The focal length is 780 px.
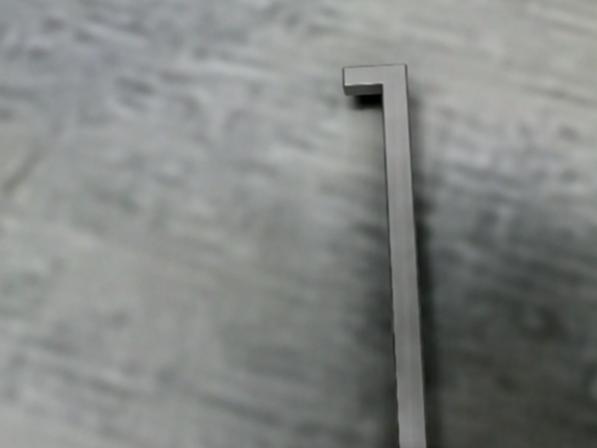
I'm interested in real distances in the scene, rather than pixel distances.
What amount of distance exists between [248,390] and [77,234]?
3.2 centimetres

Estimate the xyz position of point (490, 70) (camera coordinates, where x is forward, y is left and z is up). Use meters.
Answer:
(0.109, -0.027, 0.022)

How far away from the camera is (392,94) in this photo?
0.100 m

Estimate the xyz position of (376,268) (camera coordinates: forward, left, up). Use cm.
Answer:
(10.3, -1.0, -0.6)

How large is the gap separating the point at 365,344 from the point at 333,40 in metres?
0.044

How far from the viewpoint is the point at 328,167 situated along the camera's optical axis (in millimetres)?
108

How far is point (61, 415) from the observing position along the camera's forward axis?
10.3 cm

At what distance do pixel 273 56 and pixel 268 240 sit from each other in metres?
0.027

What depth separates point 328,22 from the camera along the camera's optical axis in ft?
0.374

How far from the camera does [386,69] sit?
0.102 metres

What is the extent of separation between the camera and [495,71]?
108mm

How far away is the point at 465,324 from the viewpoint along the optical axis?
0.325 feet

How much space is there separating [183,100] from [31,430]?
0.048m

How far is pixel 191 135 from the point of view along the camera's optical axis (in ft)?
0.367

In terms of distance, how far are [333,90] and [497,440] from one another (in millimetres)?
52

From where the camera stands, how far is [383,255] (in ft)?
0.338

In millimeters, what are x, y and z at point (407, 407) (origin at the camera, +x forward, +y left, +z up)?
(89, -13, -21)
